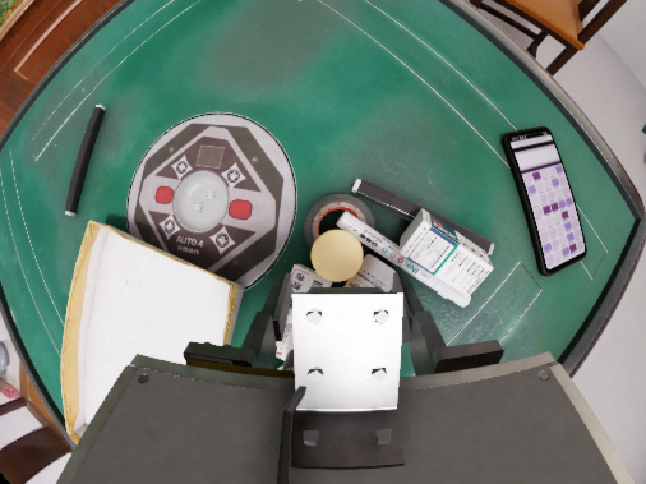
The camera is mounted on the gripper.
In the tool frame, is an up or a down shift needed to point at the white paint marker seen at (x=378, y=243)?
In gripper coordinates, pointing straight at the white paint marker seen at (x=378, y=243) requires the gripper to move down.
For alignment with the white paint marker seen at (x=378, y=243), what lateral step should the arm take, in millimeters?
Looks like 31 mm right.
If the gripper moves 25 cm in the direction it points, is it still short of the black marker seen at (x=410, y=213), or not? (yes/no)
No
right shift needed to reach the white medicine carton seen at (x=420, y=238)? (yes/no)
Yes
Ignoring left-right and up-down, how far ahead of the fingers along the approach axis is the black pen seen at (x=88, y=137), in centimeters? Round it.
The black pen seen at (x=88, y=137) is 15 cm ahead.
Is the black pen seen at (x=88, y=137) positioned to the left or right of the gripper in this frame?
Left, no doubt.
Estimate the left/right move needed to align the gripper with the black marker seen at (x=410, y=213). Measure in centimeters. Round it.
6 cm right, more or less.
